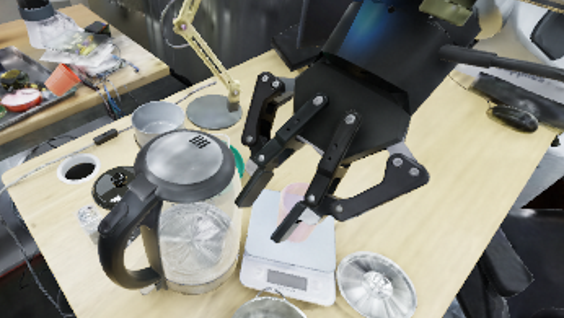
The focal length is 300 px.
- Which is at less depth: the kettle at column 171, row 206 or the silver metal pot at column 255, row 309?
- the kettle
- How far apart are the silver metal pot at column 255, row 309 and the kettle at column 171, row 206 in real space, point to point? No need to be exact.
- 0.23 m
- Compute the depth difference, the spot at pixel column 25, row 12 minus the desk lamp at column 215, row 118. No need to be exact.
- 0.19 m
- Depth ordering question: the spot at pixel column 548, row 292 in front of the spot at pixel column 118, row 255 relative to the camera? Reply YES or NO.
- NO
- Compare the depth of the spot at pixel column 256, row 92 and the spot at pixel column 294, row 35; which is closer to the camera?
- the spot at pixel column 256, row 92
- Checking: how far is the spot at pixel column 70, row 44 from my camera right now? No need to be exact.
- 0.98 m
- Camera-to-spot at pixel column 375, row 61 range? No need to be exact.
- 0.19 m
